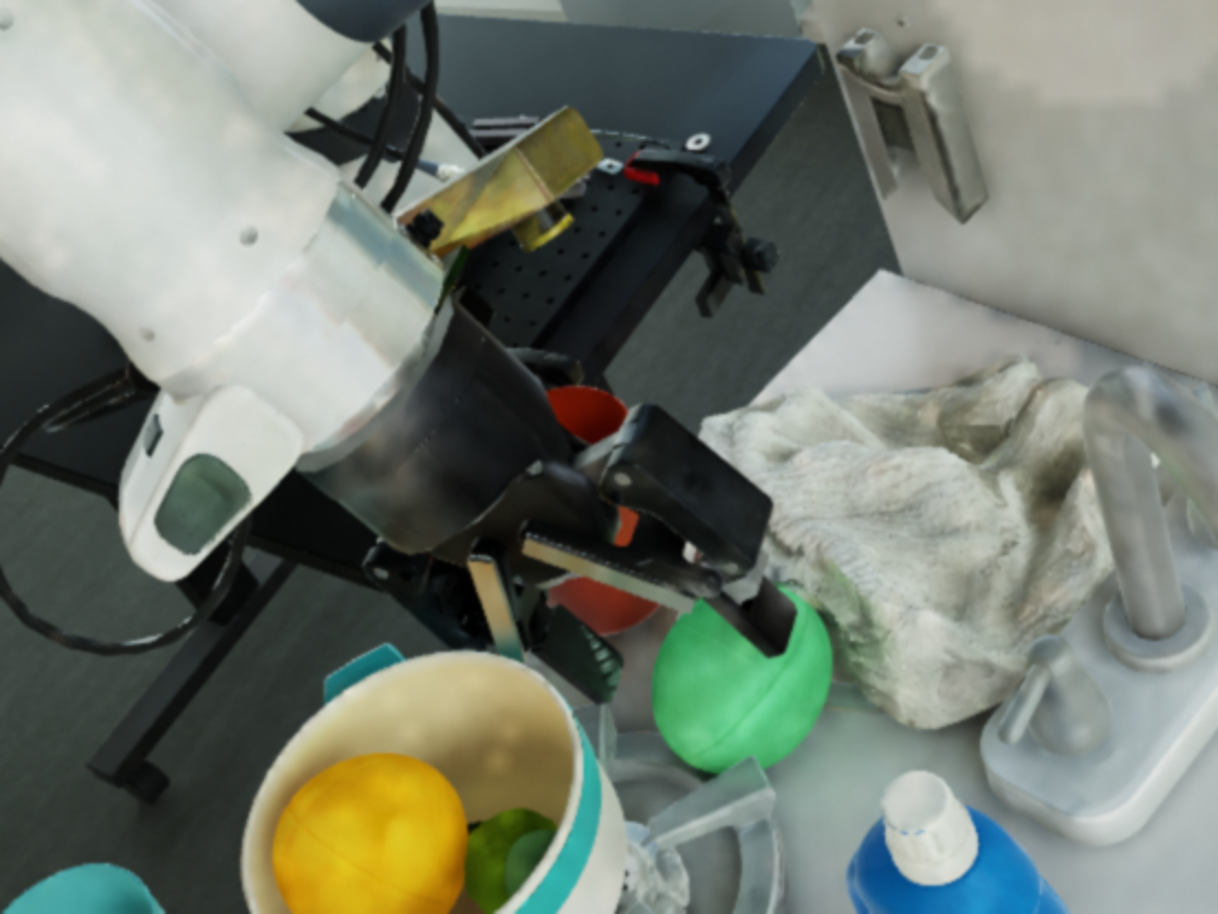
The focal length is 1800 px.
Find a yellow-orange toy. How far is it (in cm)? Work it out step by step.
Pixel: (395, 809)
Edges: (275, 833), (466, 833)
Size in pixels = 466 - 275 = 191 px
Actual size: about 6.4 cm
Distance from the camera = focal length * actual size / size in pixels = 1800 * 6.4 / 191 = 60.3 cm
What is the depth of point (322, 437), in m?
0.540
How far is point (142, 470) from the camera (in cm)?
56.1
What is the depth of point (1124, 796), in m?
0.587
